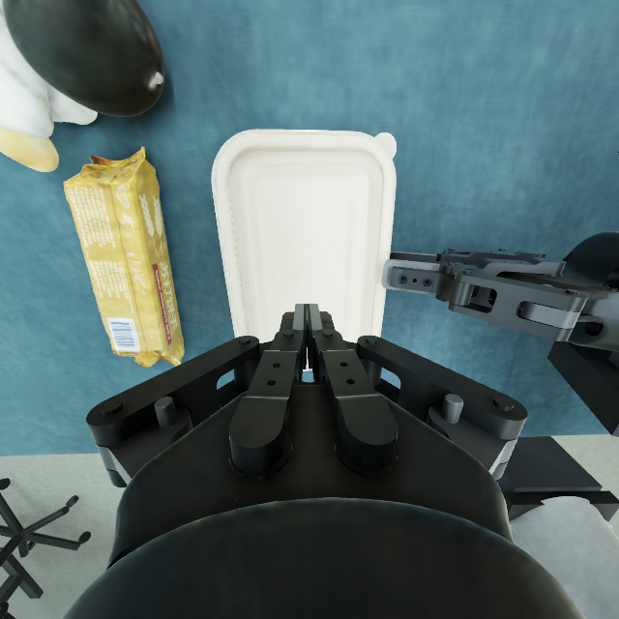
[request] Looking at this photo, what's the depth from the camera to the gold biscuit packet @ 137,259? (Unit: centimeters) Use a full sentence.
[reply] The z-distance from the camera to the gold biscuit packet @ 137,259 is 21.2 centimeters.
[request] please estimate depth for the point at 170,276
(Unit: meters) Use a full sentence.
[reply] The camera sees the point at 170,276 at a depth of 0.262 meters.
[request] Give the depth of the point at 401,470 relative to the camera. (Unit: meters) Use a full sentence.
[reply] The range from the camera to the point at 401,470 is 0.059 meters.
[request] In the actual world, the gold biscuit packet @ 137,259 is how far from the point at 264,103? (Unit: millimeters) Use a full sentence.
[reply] distance from the gold biscuit packet @ 137,259 to the point at 264,103 is roughly 162 millimeters
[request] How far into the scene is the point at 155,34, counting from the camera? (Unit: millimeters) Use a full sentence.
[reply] Looking through the camera, the point at 155,34 is about 171 millimeters away.
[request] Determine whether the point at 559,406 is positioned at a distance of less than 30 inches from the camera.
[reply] Yes
